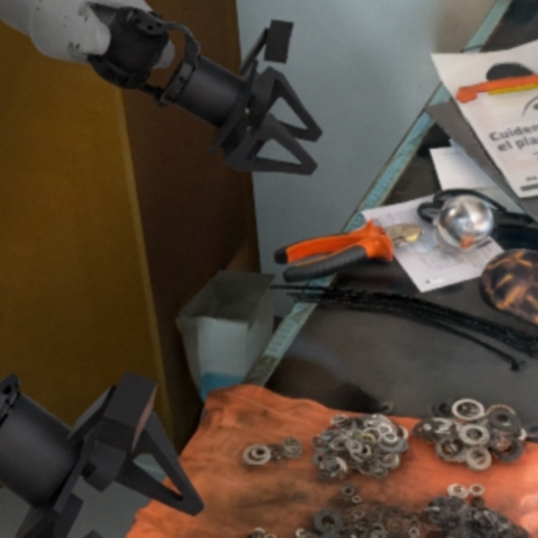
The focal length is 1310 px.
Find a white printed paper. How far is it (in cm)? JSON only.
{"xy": [520, 147], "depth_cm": 145.6}
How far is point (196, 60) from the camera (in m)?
1.334
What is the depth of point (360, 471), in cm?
113.6
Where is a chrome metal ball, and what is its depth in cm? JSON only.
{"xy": [468, 215], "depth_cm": 134.4}
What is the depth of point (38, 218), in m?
2.328
